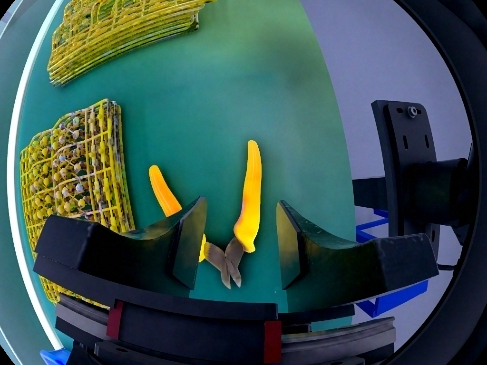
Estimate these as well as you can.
Checking point column 138, row 89 against the yellow lattice located at column 51, row 77, the one nearer my gripper is point column 138, row 89.
Compared with the jaws, point column 219, row 183 is off to the left.
The TCP must translate sideways to align with the yellow handled cutting pliers located at column 252, row 201, by 0.9 cm right.
To be level with the yellow handled cutting pliers located at column 252, row 201, the gripper must still advance 0.7 cm.
